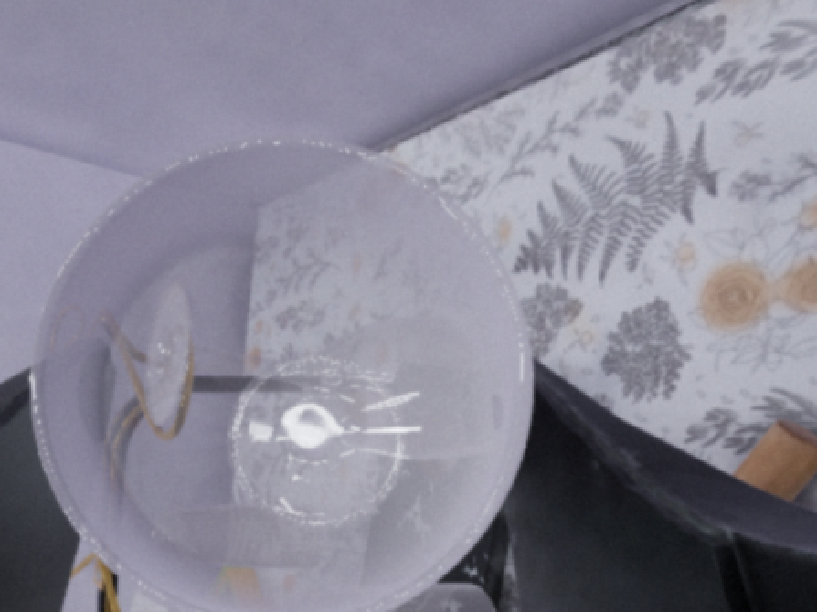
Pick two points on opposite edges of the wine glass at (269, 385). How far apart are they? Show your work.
Physical span ≈ 6.4 cm
Edges: (31, 385), (533, 385)
Span in pixels = 533 - 31 = 502 px
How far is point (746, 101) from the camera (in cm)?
43.6
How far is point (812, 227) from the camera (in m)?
0.398
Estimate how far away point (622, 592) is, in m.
0.093
